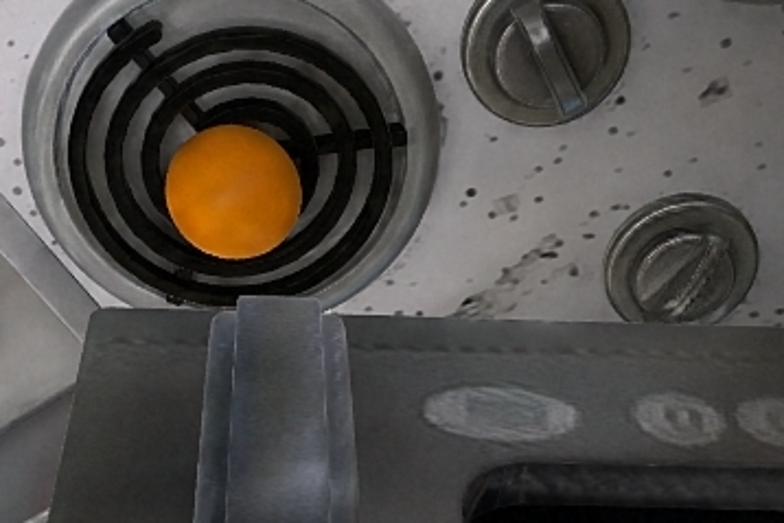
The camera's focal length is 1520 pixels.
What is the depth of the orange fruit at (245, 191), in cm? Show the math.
True size: about 4.1 cm
Edge pixels: (166, 191), (302, 191)
Size in pixels = 302 - 166 = 136 px
Distance = focal length * true size / size in pixels = 1520 * 4.1 / 136 = 45.8 cm
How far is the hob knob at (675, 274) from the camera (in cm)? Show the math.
True size: about 3.5 cm
Edge pixels: (631, 274), (735, 274)
Size in pixels = 735 - 631 = 104 px
Distance = focal length * true size / size in pixels = 1520 * 3.5 / 104 = 51.2 cm
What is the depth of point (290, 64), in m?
0.477
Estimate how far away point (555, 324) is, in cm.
26.6
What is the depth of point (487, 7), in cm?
46.9
